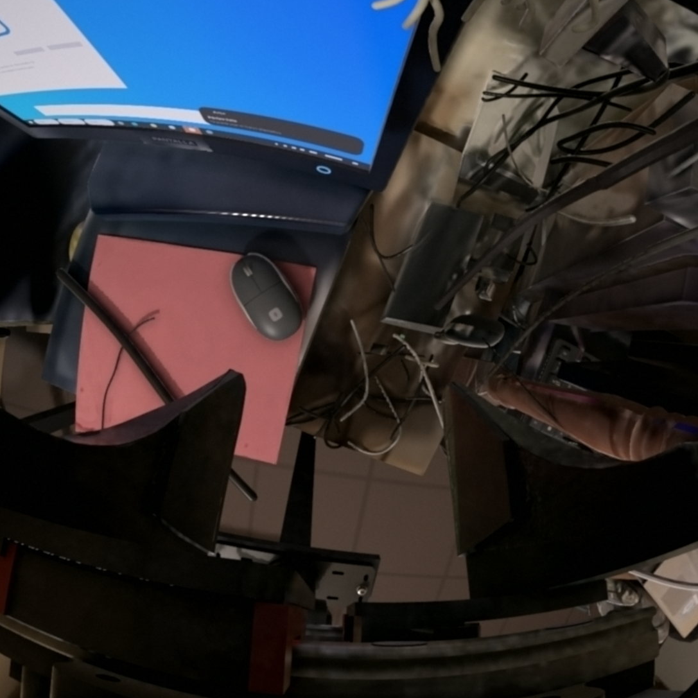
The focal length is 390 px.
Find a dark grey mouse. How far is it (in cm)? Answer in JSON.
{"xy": [255, 291], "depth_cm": 36.8}
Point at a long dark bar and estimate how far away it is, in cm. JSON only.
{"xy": [77, 289], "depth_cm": 37.6}
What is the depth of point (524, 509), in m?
0.079
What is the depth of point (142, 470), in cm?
7.7
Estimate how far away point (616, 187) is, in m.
0.277
